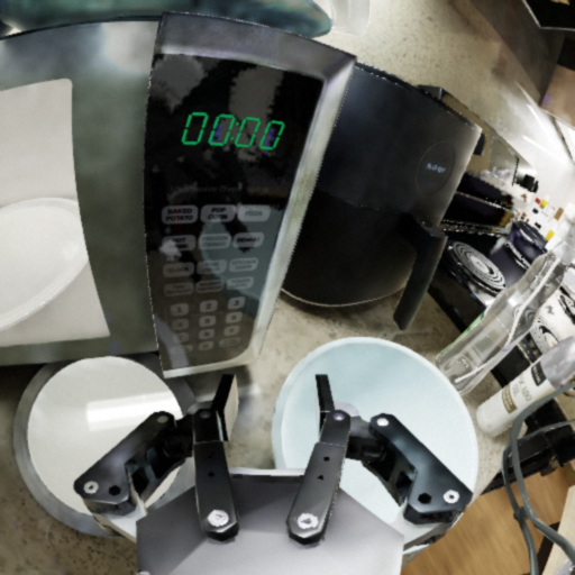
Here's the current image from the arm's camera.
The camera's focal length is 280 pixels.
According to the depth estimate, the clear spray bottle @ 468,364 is 28.6 centimeters from the camera.
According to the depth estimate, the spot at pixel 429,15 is 33.7 centimeters from the camera.
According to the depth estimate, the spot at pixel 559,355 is 19.9 centimeters from the camera.
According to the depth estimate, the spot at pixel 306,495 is 7.1 centimeters from the camera.
